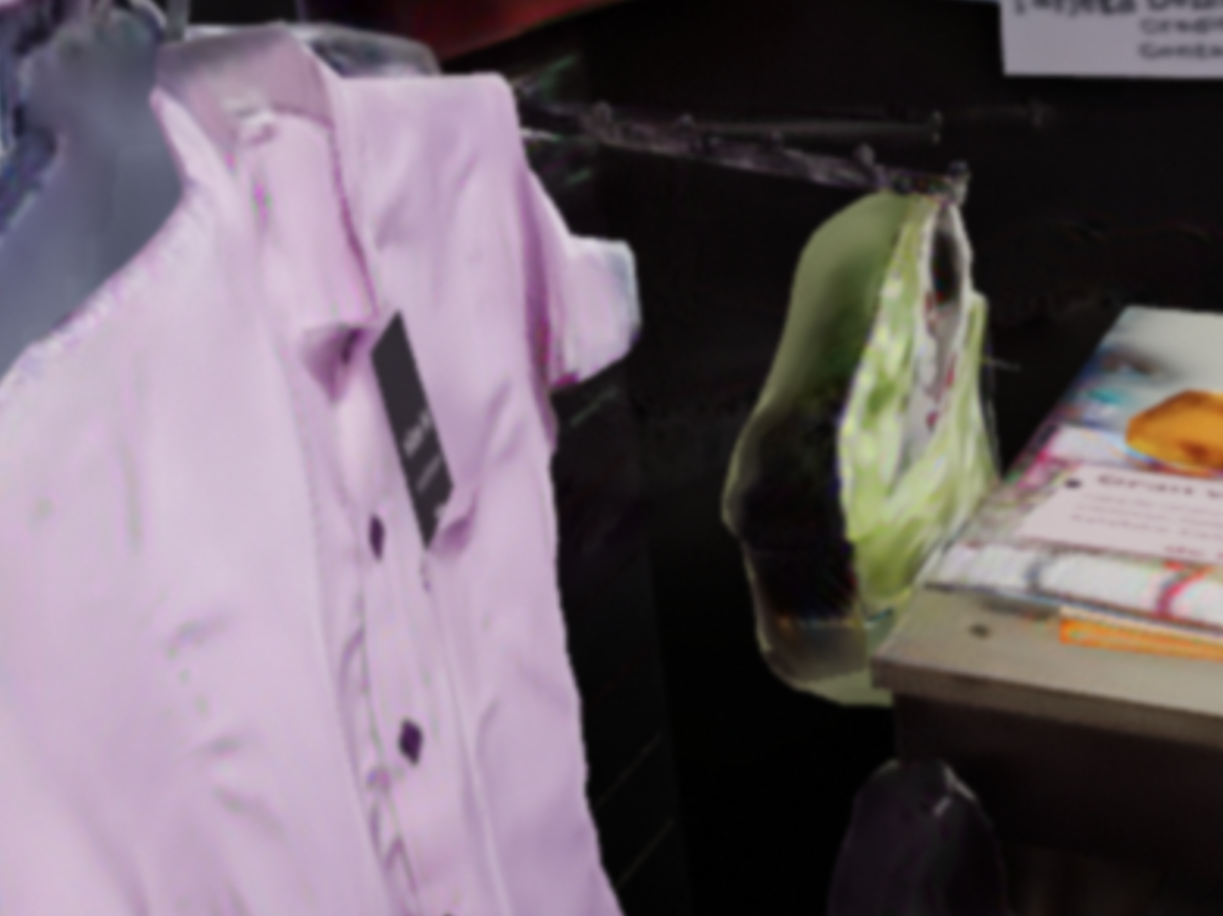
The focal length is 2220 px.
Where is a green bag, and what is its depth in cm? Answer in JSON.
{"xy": [880, 458], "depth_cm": 103.2}
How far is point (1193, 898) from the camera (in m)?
1.193
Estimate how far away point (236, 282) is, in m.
0.753
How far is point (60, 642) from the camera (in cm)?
67.7
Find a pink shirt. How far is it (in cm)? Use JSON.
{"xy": [317, 714], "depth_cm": 75.4}
